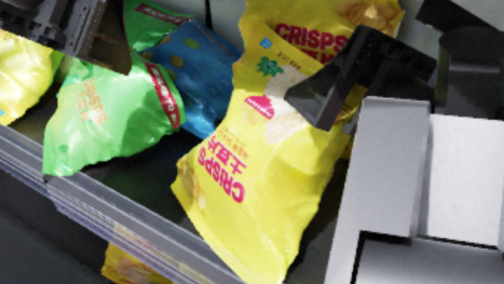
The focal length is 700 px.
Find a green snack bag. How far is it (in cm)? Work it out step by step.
Position in the image: (82, 114)
Endpoints: (43, 153), (171, 78)
Size in the image = √((171 − 43)² + (153 − 78)²) = 148 px
Real size ≈ 18.9 cm
Distance = focal length × real size / size in the image = 700 × 18.9 / 148 = 89.4 cm
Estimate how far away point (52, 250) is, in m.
1.406
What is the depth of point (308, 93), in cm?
67.2
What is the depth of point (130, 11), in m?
1.057
